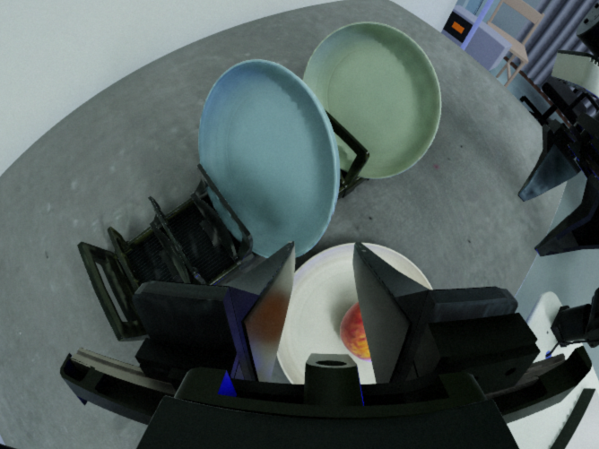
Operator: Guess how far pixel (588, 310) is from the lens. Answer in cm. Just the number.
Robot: 25.8
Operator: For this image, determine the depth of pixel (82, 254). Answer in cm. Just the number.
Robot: 23.1
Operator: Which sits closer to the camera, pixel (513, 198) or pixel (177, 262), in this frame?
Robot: pixel (177, 262)
